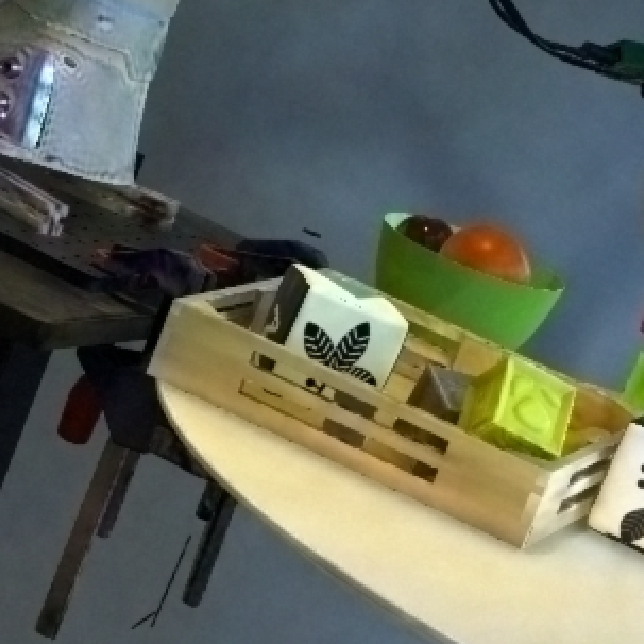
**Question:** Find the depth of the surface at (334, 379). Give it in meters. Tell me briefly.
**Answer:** Its depth is about 2.16 m.

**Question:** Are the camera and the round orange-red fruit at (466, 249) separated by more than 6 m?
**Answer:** No.

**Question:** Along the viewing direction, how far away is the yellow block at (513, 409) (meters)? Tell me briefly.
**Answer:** 2.14 m.

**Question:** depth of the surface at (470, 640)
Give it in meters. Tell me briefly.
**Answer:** Maybe 1.90 m.

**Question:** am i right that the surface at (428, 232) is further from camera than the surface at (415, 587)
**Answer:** Yes.

